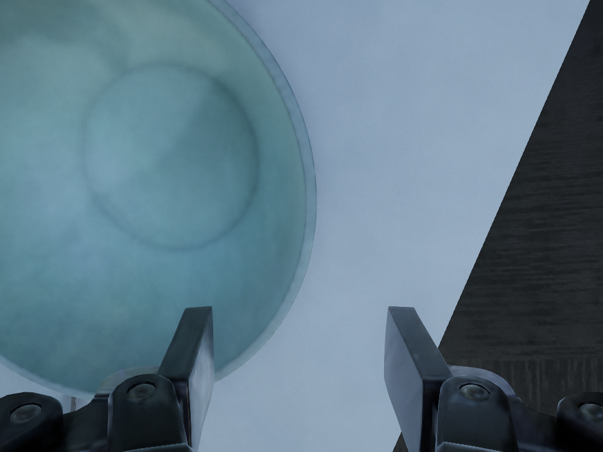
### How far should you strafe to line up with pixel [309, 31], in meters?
0.007 metres right.

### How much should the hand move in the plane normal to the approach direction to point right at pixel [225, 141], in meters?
0.029 metres left, 0.041 metres up.

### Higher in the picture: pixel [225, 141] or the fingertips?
Pixel [225, 141].

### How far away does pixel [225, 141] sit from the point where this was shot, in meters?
0.233 metres.

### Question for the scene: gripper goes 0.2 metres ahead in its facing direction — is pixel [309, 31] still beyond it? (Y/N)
N.

